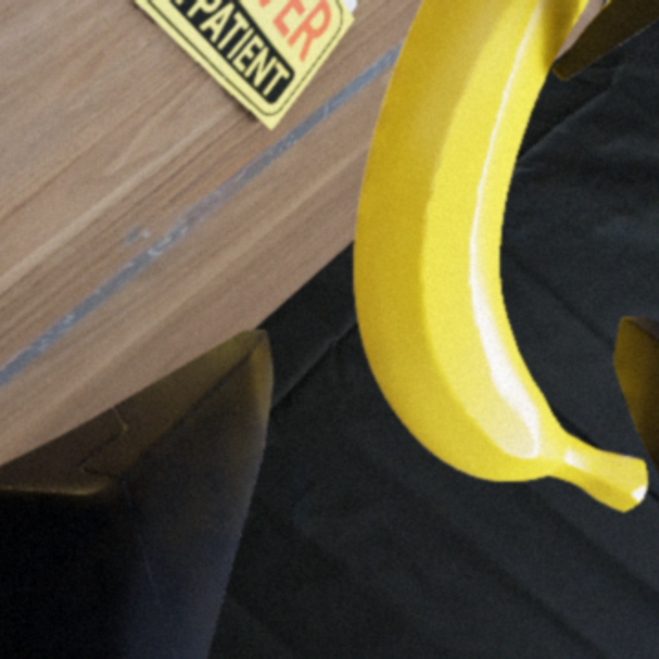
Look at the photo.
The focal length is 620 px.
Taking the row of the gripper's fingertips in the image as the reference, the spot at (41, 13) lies above it.
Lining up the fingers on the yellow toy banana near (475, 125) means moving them 9 millimetres right and 34 millimetres up.
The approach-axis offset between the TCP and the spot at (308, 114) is 426 millimetres.
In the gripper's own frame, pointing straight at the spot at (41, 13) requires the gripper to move up.
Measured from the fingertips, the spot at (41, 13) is 283 millimetres away.
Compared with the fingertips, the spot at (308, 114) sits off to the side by 68 millimetres left.
